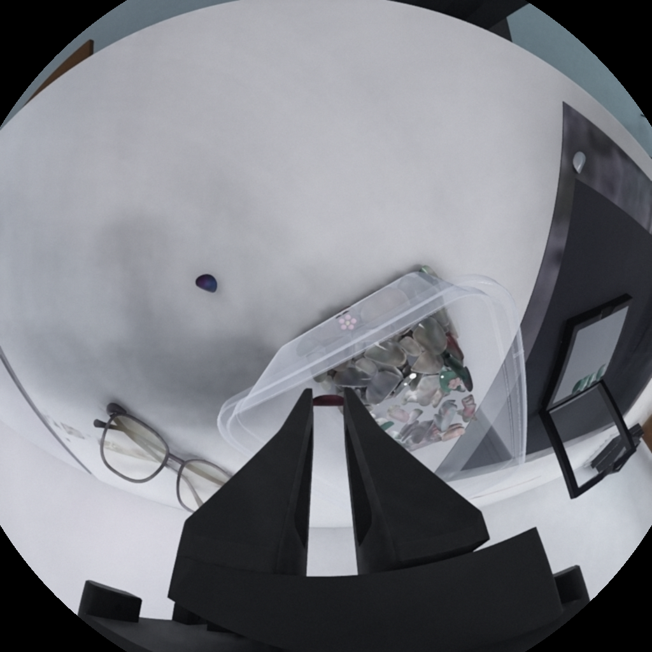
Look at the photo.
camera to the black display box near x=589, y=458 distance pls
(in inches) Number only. 4.8
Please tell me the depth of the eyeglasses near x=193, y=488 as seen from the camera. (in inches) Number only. 7.0
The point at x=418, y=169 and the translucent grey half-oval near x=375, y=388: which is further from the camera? translucent grey half-oval near x=375, y=388
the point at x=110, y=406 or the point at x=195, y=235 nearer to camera point at x=195, y=235
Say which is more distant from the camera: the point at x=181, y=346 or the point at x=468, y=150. point at x=181, y=346
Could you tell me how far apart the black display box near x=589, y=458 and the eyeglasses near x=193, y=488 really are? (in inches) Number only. 13.6
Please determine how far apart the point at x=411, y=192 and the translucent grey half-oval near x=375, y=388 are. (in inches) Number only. 3.8
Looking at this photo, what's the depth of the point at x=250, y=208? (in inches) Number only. 3.9
